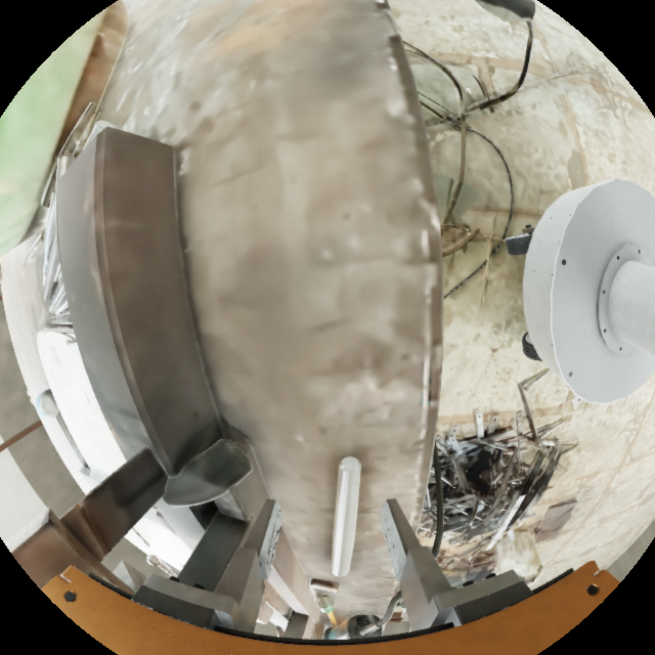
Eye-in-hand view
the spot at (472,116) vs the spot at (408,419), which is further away spot at (472,116)
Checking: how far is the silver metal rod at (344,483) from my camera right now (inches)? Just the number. 4.8
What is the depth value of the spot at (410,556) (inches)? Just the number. 2.6
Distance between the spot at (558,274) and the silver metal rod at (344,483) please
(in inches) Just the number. 21.1
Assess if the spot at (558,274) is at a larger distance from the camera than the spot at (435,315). yes
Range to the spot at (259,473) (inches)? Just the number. 5.9
